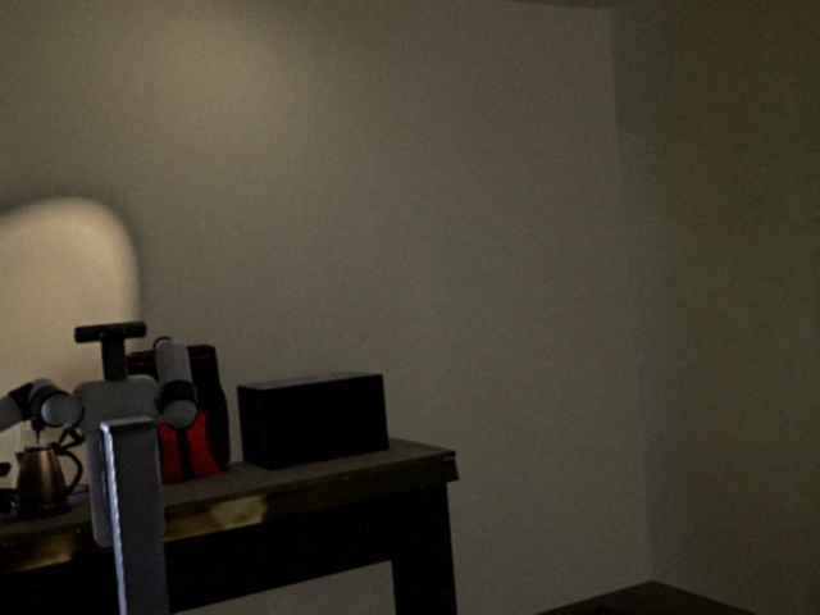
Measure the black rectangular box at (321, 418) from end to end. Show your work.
True span ≈ 54.3 cm
Edges: (240, 429), (385, 411)
Span in pixels = √((385 − 240)² + (429 − 411)²) = 146 px
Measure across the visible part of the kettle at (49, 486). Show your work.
True span ≈ 20.9 cm
Edges: (49, 442), (49, 511)
Span in pixels = 511 − 442 = 69 px
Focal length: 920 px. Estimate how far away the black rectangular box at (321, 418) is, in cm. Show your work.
Distance = focal length × true span ÷ span in pixels = 920 × 54.3 ÷ 146 = 342.2 cm
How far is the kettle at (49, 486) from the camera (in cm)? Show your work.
Distance = focal length × true span ÷ span in pixels = 920 × 20.9 ÷ 69 = 278.7 cm
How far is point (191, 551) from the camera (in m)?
3.350
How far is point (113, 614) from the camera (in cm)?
321.0
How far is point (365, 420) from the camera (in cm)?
341.6
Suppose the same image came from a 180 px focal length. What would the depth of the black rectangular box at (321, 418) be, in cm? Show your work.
Distance = focal length × true span ÷ span in pixels = 180 × 54.3 ÷ 146 = 66.9 cm
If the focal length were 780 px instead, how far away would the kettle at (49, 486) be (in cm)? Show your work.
Distance = focal length × true span ÷ span in pixels = 780 × 20.9 ÷ 69 = 236.3 cm
